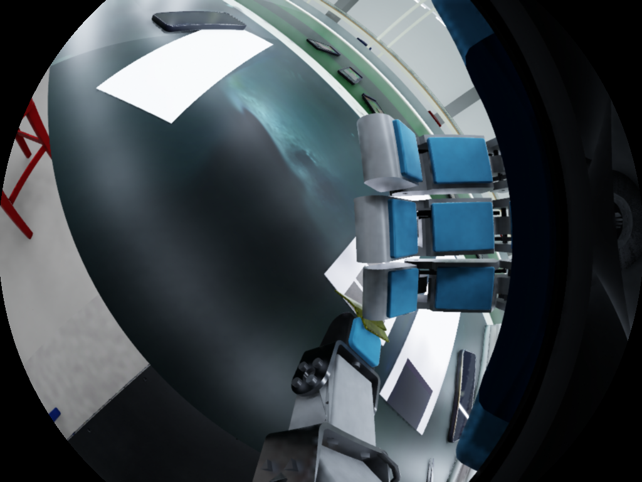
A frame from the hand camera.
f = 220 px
For the black smartphone located at x=464, y=413 versus the white conveyor side rail located at x=259, y=21, the deeper object is the white conveyor side rail.
The spot at pixel x=337, y=61 is at a depth of forty-six centimetres.
From the lens, the white paper sheet located at x=212, y=58 is about nineteen centimetres away.
The range from the camera to the spot at pixel x=128, y=298 is nine centimetres.
Between the spot at pixel x=203, y=447 and the spot at pixel x=215, y=289, the one more in the foreground is the spot at pixel x=215, y=289.
Relative to the camera, the spot at pixel x=271, y=334 sits at a depth of fourteen centimetres.
From the camera's viewpoint, the closer of the spot at pixel x=503, y=371 and the spot at pixel x=135, y=144 is the spot at pixel x=503, y=371.
The distance of the spot at pixel x=337, y=61 from the black smartphone located at x=464, y=413 is about eighty-one centimetres.
